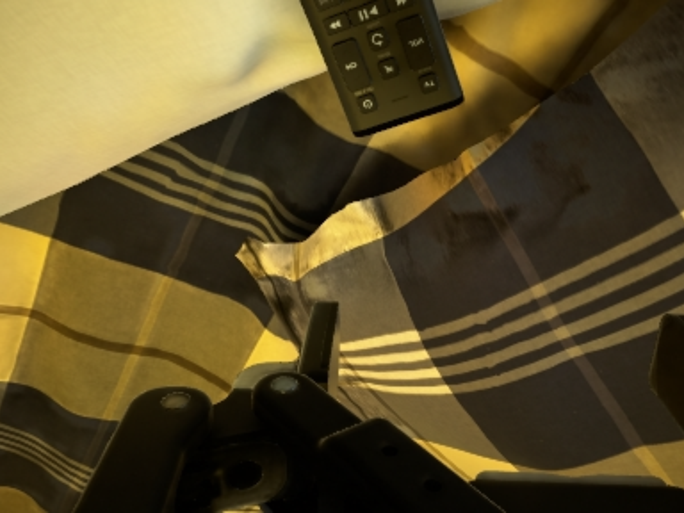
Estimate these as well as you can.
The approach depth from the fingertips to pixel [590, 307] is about 4 inches.
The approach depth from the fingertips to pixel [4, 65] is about 5 inches.
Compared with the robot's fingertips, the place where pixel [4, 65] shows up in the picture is higher.
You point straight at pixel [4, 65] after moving 7 inches to the left and 2 inches up.
